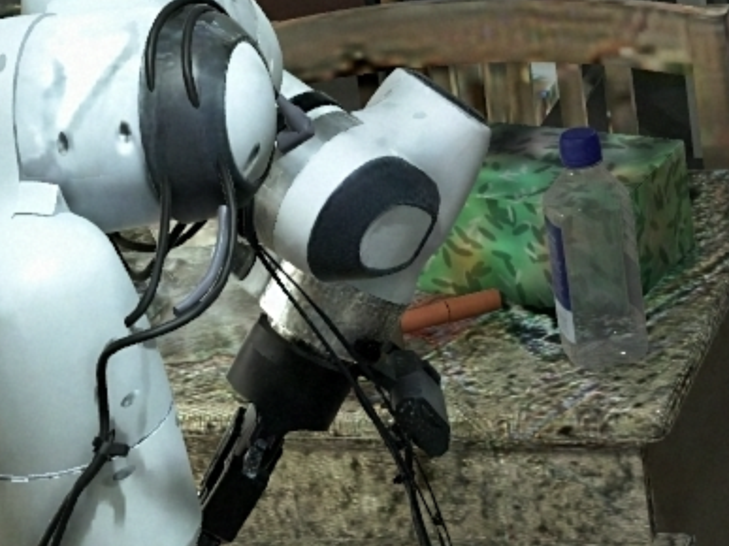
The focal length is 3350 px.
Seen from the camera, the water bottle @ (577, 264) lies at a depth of 2.5 metres.
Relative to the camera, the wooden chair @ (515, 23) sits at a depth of 3.1 metres.
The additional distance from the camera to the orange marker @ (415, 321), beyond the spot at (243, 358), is 0.5 metres.
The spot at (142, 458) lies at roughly 1.6 metres from the camera.
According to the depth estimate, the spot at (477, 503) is 2.5 metres from the camera.
